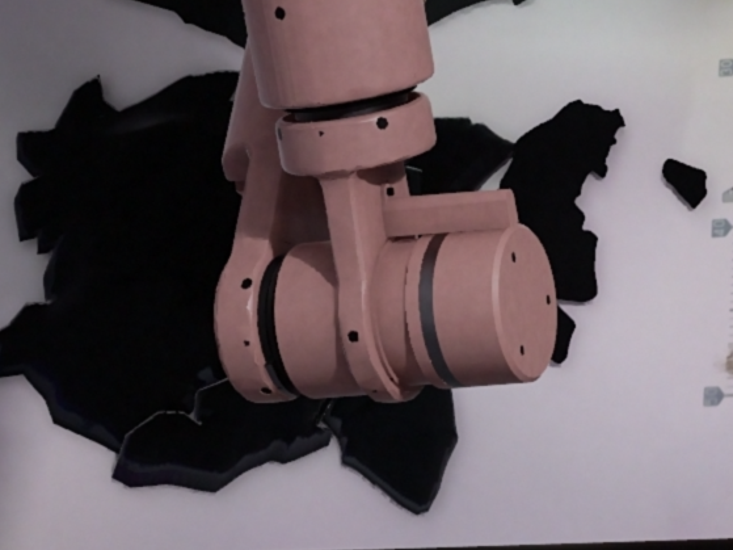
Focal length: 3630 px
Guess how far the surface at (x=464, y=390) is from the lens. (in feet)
6.6 ft
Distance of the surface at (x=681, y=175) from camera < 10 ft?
yes
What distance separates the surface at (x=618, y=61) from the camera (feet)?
6.8 ft
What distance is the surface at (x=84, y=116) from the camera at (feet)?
7.1 ft
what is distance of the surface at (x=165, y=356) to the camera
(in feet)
6.8 ft
